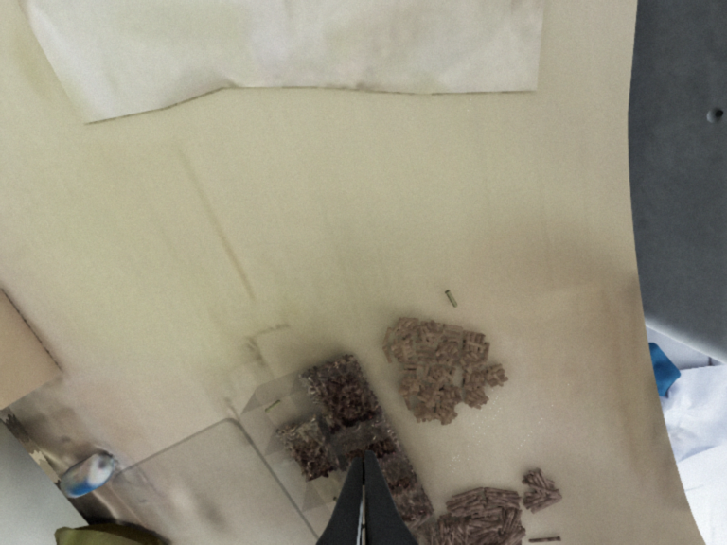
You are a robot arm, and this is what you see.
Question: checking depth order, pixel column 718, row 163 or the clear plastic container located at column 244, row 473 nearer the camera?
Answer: The clear plastic container located at column 244, row 473, it seems.

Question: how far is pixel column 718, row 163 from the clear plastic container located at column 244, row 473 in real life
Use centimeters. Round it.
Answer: It's about 35 centimeters.

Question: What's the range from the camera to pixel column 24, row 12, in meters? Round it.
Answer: Roughly 0.11 meters.

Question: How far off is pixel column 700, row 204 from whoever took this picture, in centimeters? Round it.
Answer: 21 centimeters from the camera.

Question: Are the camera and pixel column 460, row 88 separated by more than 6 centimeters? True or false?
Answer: True

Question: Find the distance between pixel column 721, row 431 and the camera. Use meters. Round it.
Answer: Approximately 0.44 meters.

